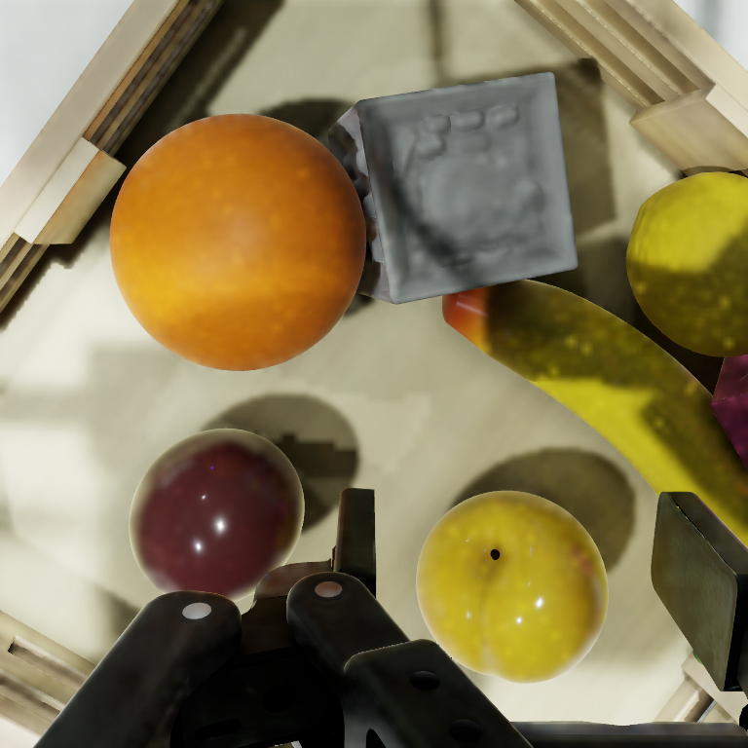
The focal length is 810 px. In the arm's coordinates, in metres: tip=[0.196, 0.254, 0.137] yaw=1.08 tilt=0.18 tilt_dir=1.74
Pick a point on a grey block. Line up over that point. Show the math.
Grey block: pixel (480, 146)
Spot straight below the gripper: (405, 412)
Gap right in the picture ≈ 0.008 m
Gap up in the picture ≈ 0.085 m
Picture right, in the arm's axes = (cos(yaw), sin(yaw)) = (cos(1.08), sin(1.08)) = (0.471, 0.882)
Picture up, in the arm's axes = (-sin(yaw), cos(yaw)) = (-0.882, 0.471)
Move = gap right × picture right + gap up × picture up = 0.008 × (0.471, 0.882) + 0.085 × (-0.882, 0.471) = (-0.071, 0.047) m
Goal = tip + move = (0.196, 0.254) + (-0.071, 0.047) = (0.125, 0.301) m
Length of the move = √((-0.071)² + 0.047²) = 0.085 m
Lined up before the move (within 0.02 m)? 0.085 ≥ 0.02, so no
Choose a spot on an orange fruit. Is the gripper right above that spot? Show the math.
Orange fruit: pixel (238, 268)
Spot straight below the gripper: (405, 412)
Gap right in the picture ≈ -0.057 m
Gap up in the picture ≈ 0.051 m
Picture right, in the arm's axes = (cos(yaw), sin(yaw)) = (cos(1.08), sin(1.08)) = (0.471, 0.882)
Picture up, in the arm's axes = (-sin(yaw), cos(yaw)) = (-0.882, 0.471)
Move = gap right × picture right + gap up × picture up = -0.057 × (0.471, 0.882) + 0.051 × (-0.882, 0.471) = (-0.072, -0.026) m
Goal = tip + move = (0.196, 0.254) + (-0.072, -0.026) = (0.124, 0.228) m
Length of the move = √((-0.072)² + (-0.026)²) = 0.077 m
Lined up (within 0.02 m)? 0.077 ≥ 0.02, so no
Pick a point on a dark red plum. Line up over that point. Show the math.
Dark red plum: pixel (191, 533)
Spot straight below the gripper: (405, 412)
Gap right in the picture ≈ -0.071 m
Gap up in the picture ≈ -0.022 m
Picture right, in the arm's axes = (cos(yaw), sin(yaw)) = (cos(1.08), sin(1.08)) = (0.471, 0.882)
Picture up, in the arm's axes = (-sin(yaw), cos(yaw)) = (-0.882, 0.471)
Move = gap right × picture right + gap up × picture up = -0.071 × (0.471, 0.882) + (-0.022) × (-0.882, 0.471) = (-0.014, -0.073) m
Goal = tip + move = (0.196, 0.254) + (-0.014, -0.073) = (0.182, 0.181) m
Length of the move = √((-0.014)² + (-0.073)²) = 0.074 m
Lined up before the move (within 0.02 m)? 0.074 ≥ 0.02, so no
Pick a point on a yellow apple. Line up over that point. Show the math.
Yellow apple: pixel (498, 609)
Spot straight below the gripper: (405, 412)
Gap right in the picture ≈ 0.017 m
Gap up in the picture ≈ -0.047 m
Picture right, in the arm's axes = (cos(yaw), sin(yaw)) = (cos(1.08), sin(1.08)) = (0.471, 0.882)
Picture up, in the arm's axes = (-sin(yaw), cos(yaw)) = (-0.882, 0.471)
Move = gap right × picture right + gap up × picture up = 0.017 × (0.471, 0.882) + (-0.047) × (-0.882, 0.471) = (0.049, -0.007) m
Goal = tip + move = (0.196, 0.254) + (0.049, -0.007) = (0.245, 0.247) m
Length of the move = √(0.049² + (-0.007)²) = 0.049 m
Lined up before the move (within 0.02 m)? 0.049 ≥ 0.02, so no
